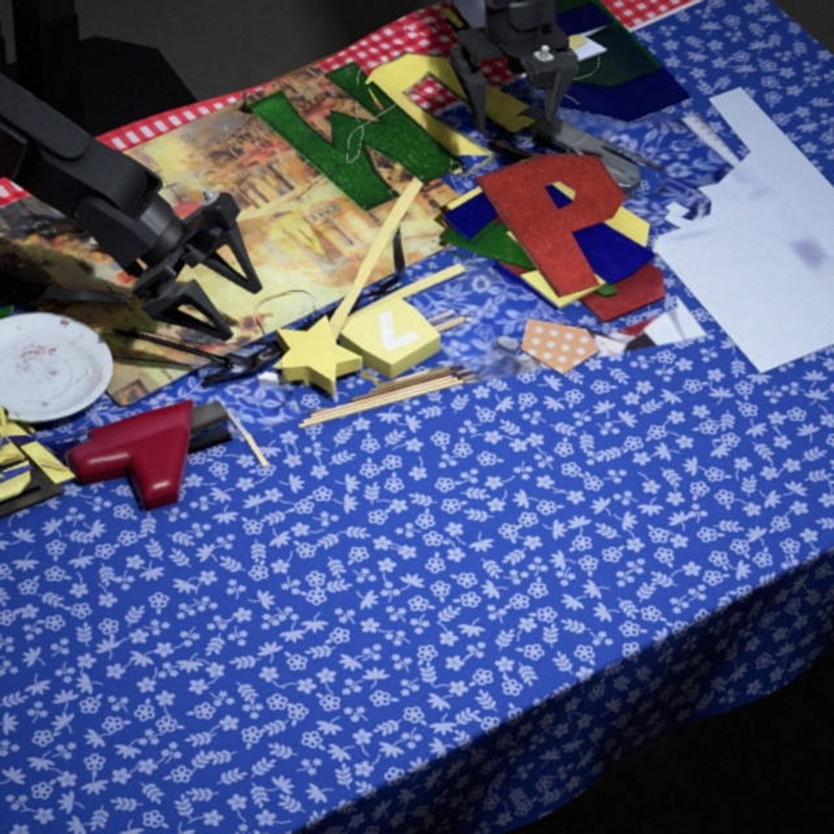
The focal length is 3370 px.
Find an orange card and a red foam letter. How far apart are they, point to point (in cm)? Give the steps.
Orange card: pixel (545, 347), depth ≈ 340.1 cm
Red foam letter: pixel (538, 231), depth ≈ 348.3 cm
Offset in the image plane ≈ 12.2 cm
Depth offset = 348.3 - 340.1 = 8.2 cm
Total distance = √(offset in the image plane² + depth offset²) = √(12.2² + 8.2²) = 14.7 cm
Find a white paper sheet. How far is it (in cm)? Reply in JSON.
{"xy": [777, 203], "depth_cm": 355.6}
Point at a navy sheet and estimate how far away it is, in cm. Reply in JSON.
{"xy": [657, 82], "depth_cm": 368.2}
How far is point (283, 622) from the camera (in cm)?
314.8
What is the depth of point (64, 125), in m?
3.24
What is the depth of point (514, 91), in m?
3.66
